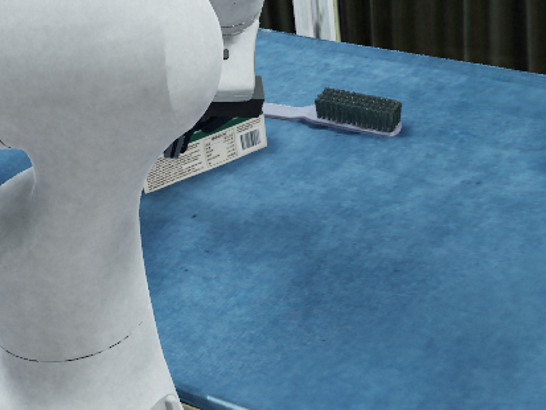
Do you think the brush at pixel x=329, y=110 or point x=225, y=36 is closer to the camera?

Point x=225, y=36, I think.

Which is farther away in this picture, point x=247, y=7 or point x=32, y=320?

Point x=247, y=7 is further away.

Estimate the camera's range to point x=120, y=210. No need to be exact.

Estimated at 76 cm.

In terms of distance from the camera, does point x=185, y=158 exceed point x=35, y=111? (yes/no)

yes

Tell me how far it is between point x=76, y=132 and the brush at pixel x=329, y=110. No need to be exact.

Around 64 cm.

